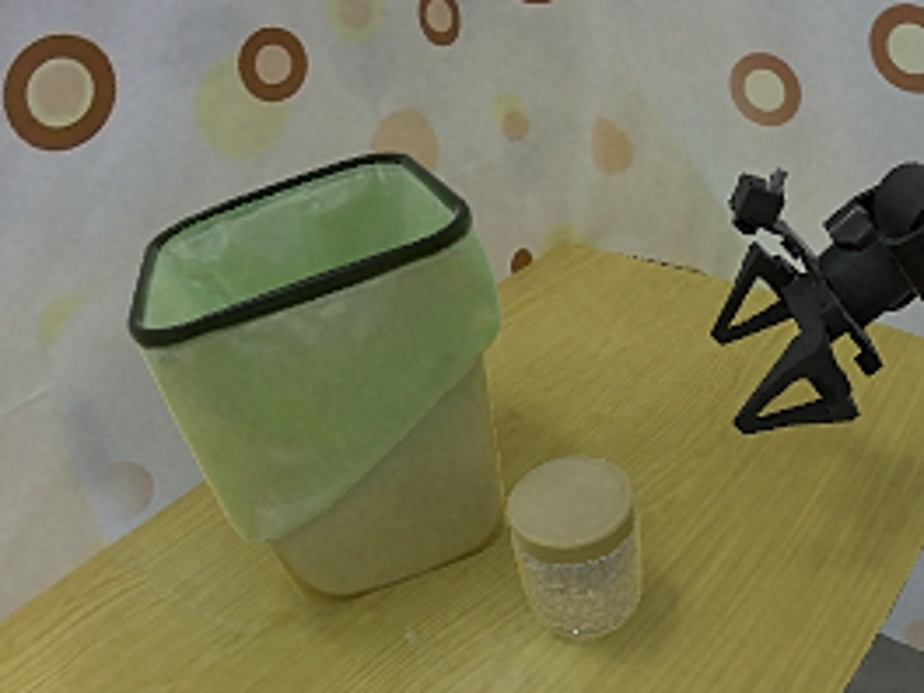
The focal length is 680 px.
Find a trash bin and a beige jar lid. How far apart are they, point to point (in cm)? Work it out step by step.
Trash bin: at (330, 393), depth ≈ 40.9 cm
Beige jar lid: at (572, 512), depth ≈ 40.7 cm
Gap across the image ≈ 16.5 cm
Depth gap = 40.9 - 40.7 = 0.2 cm
Total distance = √(gap across the image² + depth gap²) = √(16.5² + 0.2²) = 16.5 cm
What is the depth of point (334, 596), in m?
0.538
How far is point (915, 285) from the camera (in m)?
0.325
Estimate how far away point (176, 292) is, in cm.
49.0
